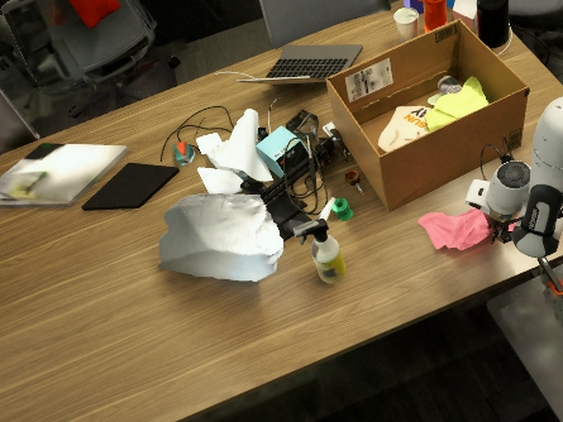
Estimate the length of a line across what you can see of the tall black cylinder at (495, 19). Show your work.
Real span ≈ 10.6 cm
Edge pixels: (477, 20), (508, 19)
Apparent span = √((508 - 477)² + (20 - 19)²) = 31 px
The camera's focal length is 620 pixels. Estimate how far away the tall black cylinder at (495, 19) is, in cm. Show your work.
Depth = focal length × real span / apparent span = 620 × 10.6 / 31 = 212.0 cm
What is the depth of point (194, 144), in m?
2.141
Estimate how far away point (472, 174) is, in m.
1.857
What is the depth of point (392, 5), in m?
2.394
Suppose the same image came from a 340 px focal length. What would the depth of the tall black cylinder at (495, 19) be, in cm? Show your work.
Depth = focal length × real span / apparent span = 340 × 10.6 / 31 = 116.3 cm
